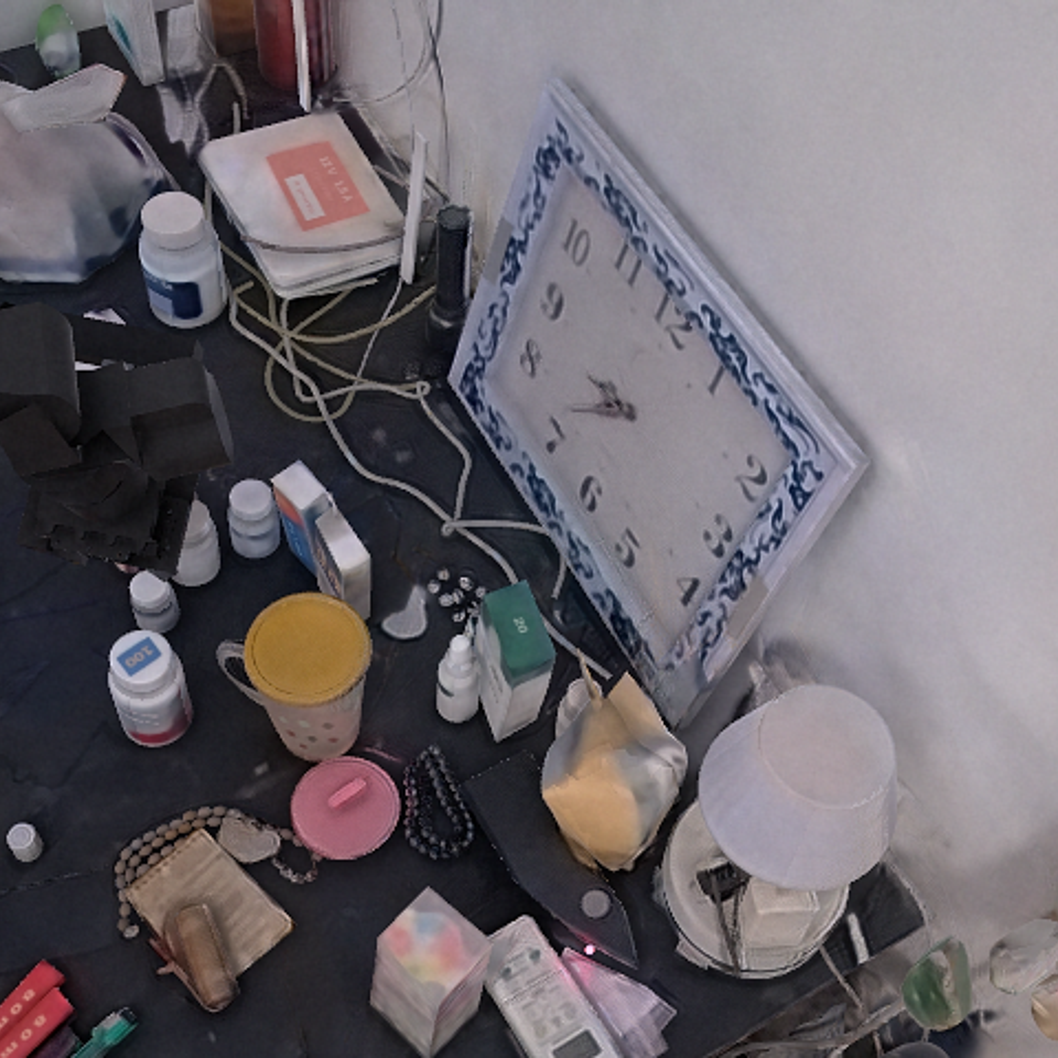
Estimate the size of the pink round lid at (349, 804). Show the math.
Physical size: about 7.5 cm
Endpoints: (295, 832), (394, 783)
Size in pixels = sqrt((394 - 295)^2 + (832 - 783)^2) = 110 px
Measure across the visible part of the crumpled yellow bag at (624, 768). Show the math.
Physical size: about 9.6 cm
Endpoints: (551, 746), (681, 786)
Size in pixels = sqrt((681 - 551)^2 + (786 - 746)^2) = 136 px
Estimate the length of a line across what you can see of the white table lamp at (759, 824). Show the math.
Physical size: about 11.0 cm
Endpoints: (699, 794), (861, 875)
Size in pixels = sqrt((861 - 699)^2 + (875 - 794)^2) = 181 px
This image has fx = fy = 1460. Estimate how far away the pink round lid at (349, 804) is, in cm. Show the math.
Depth = focal length * physical size / size in pixels = 1460 * 7.5 / 110 = 99.5 cm
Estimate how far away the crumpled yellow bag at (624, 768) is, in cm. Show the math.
Depth = focal length * physical size / size in pixels = 1460 * 9.6 / 136 = 103.1 cm
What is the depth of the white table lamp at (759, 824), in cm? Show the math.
Depth = focal length * physical size / size in pixels = 1460 * 11.0 / 181 = 88.7 cm
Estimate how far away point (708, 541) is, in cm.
103.3
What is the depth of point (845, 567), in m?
0.97
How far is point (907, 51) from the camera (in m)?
0.72
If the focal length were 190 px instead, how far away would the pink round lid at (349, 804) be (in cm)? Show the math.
Depth = focal length * physical size / size in pixels = 190 * 7.5 / 110 = 13.0 cm
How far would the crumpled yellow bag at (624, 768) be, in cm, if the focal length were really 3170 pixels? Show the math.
Depth = focal length * physical size / size in pixels = 3170 * 9.6 / 136 = 223.8 cm
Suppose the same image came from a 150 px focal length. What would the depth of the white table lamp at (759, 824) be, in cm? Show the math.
Depth = focal length * physical size / size in pixels = 150 * 11.0 / 181 = 9.1 cm
